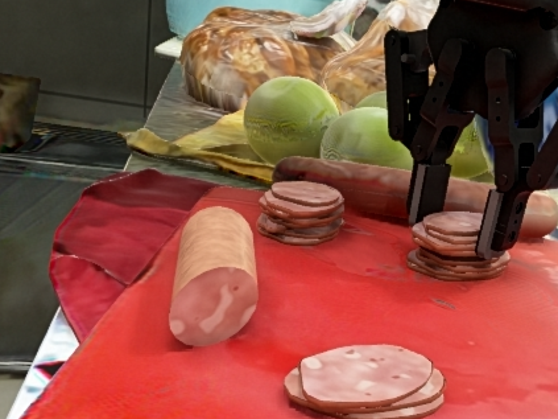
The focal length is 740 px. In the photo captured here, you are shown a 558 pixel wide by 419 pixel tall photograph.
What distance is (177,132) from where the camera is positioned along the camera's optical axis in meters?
0.694

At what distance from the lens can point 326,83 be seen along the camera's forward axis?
80.8 cm

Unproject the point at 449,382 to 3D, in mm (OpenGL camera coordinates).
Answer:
(67, -69, -285)

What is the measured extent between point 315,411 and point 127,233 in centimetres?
20.5

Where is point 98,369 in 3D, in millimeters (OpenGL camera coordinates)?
(-62, -56, -270)

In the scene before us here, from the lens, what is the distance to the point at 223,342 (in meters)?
0.298

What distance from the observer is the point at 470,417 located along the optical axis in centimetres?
26.2

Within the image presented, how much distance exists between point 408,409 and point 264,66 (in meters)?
0.592

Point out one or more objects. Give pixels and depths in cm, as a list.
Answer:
- sausage [207, 270]: 28.3 cm
- yellow cloth [203, 148]: 62.3 cm

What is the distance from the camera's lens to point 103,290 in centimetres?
35.4

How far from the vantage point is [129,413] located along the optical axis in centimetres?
24.5

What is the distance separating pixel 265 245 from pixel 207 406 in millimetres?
166

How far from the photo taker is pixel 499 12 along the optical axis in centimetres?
36.4

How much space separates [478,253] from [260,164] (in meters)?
0.234

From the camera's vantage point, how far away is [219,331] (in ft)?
0.971
